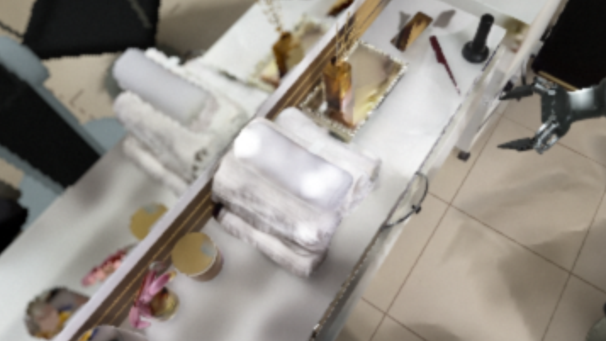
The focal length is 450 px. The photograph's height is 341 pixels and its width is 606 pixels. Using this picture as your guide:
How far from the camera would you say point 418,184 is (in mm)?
949

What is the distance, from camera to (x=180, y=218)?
0.836m

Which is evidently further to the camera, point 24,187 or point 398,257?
point 398,257

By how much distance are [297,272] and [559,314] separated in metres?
1.300

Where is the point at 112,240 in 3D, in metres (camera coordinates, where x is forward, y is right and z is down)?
(0.709, -0.281, 0.102)

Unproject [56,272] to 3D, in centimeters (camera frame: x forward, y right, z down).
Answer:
(64.5, -32.7, 13.5)

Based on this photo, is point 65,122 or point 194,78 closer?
point 65,122

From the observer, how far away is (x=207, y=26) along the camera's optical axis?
62.9 centimetres

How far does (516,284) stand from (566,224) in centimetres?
34.1

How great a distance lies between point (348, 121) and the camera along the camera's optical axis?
3.265 ft

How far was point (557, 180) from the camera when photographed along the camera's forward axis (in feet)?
6.017

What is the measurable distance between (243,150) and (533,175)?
1562mm

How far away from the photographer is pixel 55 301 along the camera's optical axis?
0.675 m

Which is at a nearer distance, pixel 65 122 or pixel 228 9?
pixel 65 122

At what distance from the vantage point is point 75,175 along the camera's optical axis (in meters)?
0.579

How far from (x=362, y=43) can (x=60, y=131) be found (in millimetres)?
729

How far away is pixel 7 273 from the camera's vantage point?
1.889ft

